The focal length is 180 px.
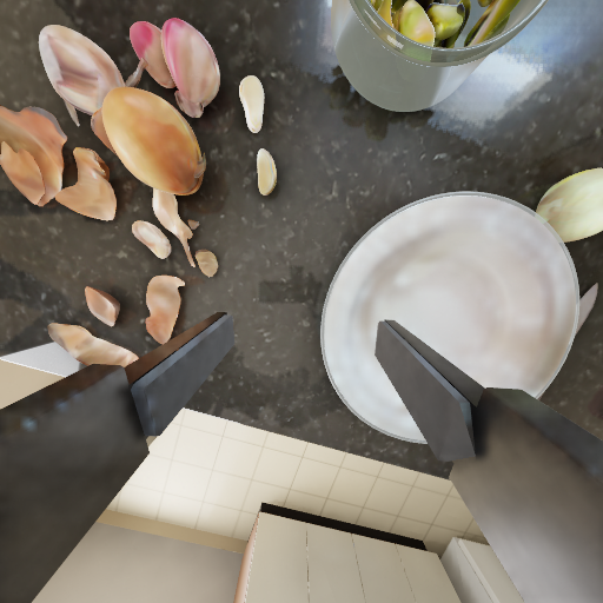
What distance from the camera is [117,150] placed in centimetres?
11.4

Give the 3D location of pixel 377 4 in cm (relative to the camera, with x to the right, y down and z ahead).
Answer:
(5.7, -22.2, 13.1)

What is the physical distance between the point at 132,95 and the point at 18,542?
0.186 m

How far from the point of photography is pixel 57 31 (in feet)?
0.368

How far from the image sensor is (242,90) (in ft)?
0.443

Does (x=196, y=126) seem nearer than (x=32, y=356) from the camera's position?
Yes

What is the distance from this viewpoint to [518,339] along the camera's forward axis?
166 millimetres

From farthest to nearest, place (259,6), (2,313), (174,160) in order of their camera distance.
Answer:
(2,313), (259,6), (174,160)

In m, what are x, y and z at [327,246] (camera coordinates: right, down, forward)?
(0.026, -0.053, 0.170)

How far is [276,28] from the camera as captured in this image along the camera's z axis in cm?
14.3

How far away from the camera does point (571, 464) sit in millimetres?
21

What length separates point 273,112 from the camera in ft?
0.499

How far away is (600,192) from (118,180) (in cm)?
39.5

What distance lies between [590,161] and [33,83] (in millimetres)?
494

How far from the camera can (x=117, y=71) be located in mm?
131

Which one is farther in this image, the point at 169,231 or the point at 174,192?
the point at 169,231

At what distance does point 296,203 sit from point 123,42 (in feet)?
0.605
